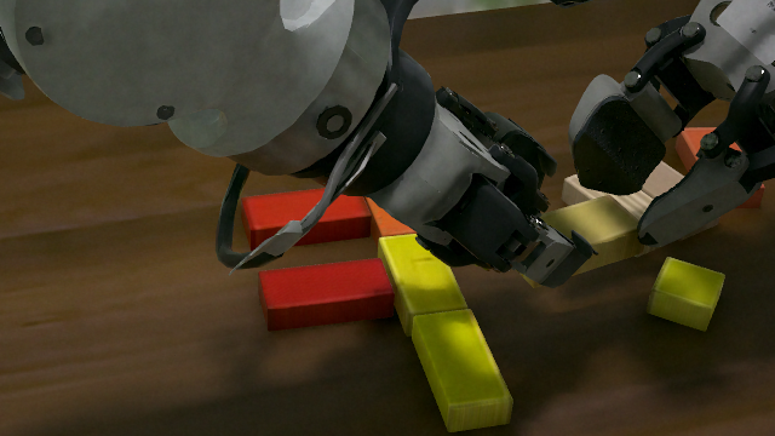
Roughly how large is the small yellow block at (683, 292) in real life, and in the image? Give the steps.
True size ~ 3.1 cm
Endpoints: (654, 283), (716, 303)
Apparent size = sqrt((716 - 654)**2 + (303 - 283)**2) = 65 px
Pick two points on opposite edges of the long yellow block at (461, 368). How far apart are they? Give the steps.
True size ~ 3.1 cm
Endpoints: (428, 382), (493, 357)
Apparent size = sqrt((493 - 428)**2 + (382 - 357)**2) = 70 px
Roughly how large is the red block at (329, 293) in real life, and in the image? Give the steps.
True size ~ 6.2 cm
Endpoints: (260, 301), (392, 287)
Apparent size = sqrt((392 - 260)**2 + (301 - 287)**2) = 133 px
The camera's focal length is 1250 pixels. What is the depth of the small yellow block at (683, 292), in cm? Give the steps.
Distance from the camera = focal length * true size / apparent size = 1250 * 3.1 / 65 = 59.6 cm
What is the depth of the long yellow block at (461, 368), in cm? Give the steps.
Distance from the camera = focal length * true size / apparent size = 1250 * 3.1 / 70 = 55.4 cm
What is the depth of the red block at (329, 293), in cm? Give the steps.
Distance from the camera = focal length * true size / apparent size = 1250 * 6.2 / 133 = 58.3 cm
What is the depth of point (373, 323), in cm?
58.8
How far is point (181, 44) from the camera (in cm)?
33.9
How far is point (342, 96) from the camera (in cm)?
39.7
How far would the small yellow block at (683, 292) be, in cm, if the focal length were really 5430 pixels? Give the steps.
Distance from the camera = focal length * true size / apparent size = 5430 * 3.1 / 65 = 259.0 cm
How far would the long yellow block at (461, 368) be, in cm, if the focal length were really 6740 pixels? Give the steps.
Distance from the camera = focal length * true size / apparent size = 6740 * 3.1 / 70 = 298.5 cm
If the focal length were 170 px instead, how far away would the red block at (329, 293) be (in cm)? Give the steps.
Distance from the camera = focal length * true size / apparent size = 170 * 6.2 / 133 = 7.9 cm
